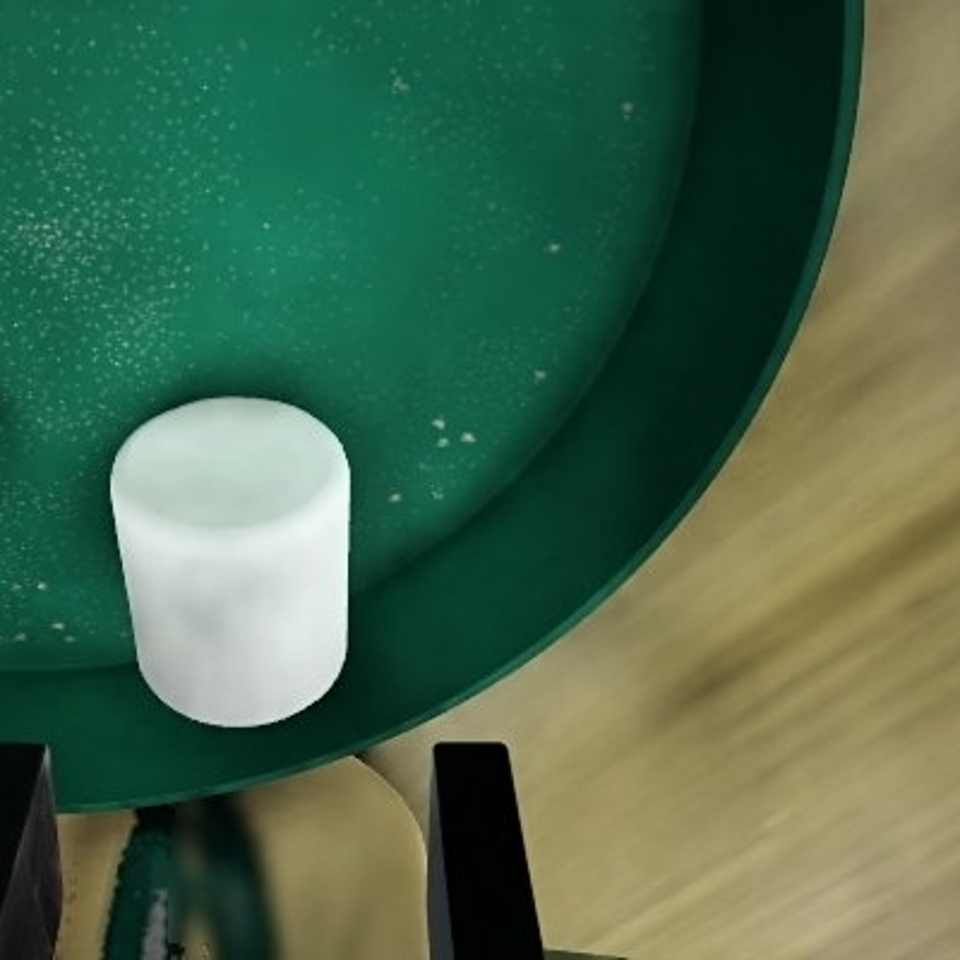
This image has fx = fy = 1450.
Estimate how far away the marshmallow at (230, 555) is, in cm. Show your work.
Real size ~ 4.0 cm
Endpoints: (230, 396), (230, 727)
Size in the image = 727 - 396 = 331 px
Distance from the camera = focal length * real size / size in the image = 1450 * 4.0 / 331 = 17.5 cm
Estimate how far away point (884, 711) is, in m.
0.223
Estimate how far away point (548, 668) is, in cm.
21.6
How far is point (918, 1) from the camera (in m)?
0.154
